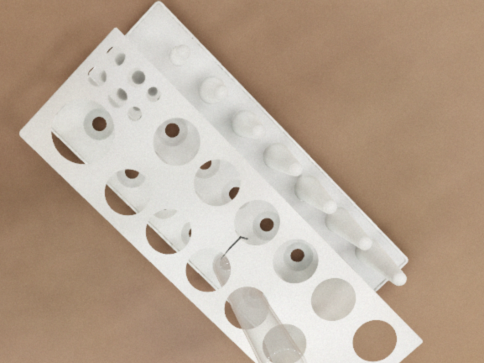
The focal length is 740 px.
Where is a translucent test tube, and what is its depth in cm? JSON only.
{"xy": [273, 360], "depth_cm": 33.6}
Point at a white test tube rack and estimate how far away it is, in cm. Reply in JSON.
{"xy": [131, 87], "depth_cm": 36.1}
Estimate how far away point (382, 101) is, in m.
0.45
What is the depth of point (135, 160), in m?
0.37
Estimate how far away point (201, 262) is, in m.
0.48
